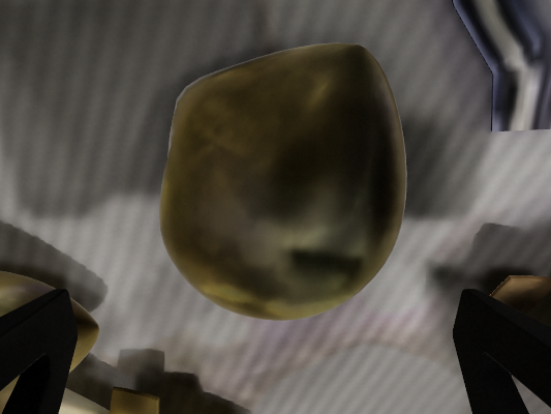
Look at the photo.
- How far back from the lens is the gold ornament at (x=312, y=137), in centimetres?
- Approximately 12 centimetres.
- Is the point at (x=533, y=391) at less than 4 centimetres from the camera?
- no
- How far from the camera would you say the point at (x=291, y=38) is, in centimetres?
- 14 centimetres from the camera.
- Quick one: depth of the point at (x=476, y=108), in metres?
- About 0.15 metres from the camera.
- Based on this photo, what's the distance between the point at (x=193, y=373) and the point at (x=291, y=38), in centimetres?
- I'd say 13 centimetres.
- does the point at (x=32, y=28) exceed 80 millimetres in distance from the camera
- yes
